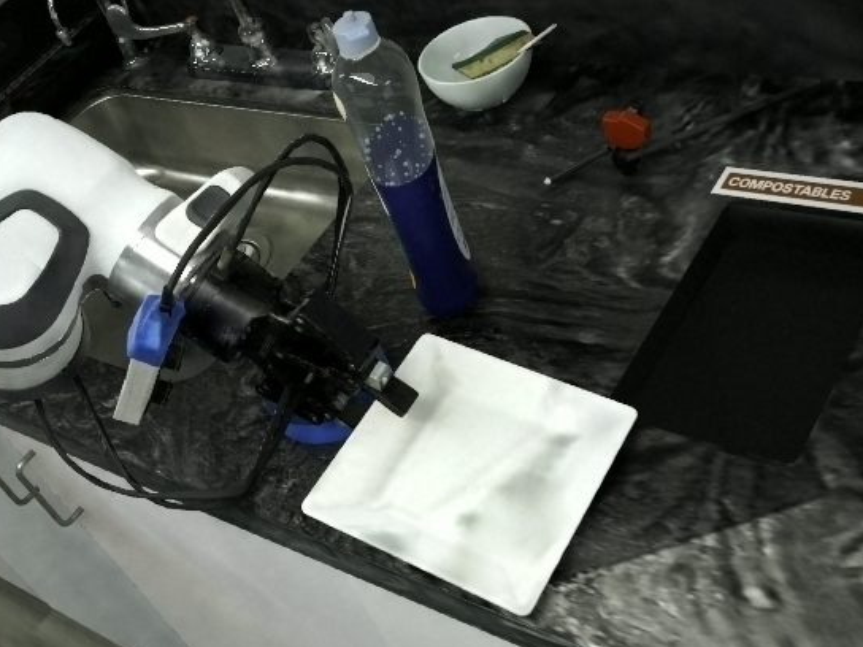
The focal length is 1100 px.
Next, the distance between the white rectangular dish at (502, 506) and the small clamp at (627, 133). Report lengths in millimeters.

approx. 373mm

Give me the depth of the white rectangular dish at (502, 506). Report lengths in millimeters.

approx. 780mm

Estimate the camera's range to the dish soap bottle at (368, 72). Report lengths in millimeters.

approx. 792mm

